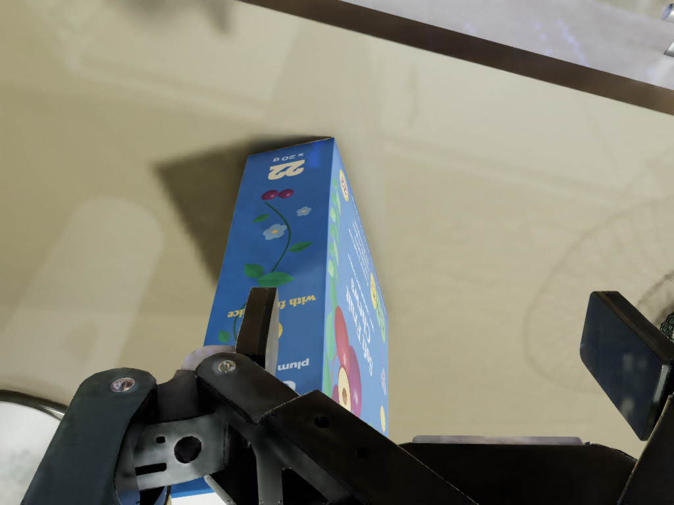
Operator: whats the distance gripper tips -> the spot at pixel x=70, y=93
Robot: About 10.8 inches
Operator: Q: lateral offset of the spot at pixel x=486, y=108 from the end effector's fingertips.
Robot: 2.5 inches to the right
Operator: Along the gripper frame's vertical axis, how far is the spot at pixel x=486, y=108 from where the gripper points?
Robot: 1.3 inches up
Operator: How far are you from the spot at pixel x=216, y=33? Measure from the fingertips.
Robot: About 8.4 inches
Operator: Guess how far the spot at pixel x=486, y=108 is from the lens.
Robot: About 13.1 inches
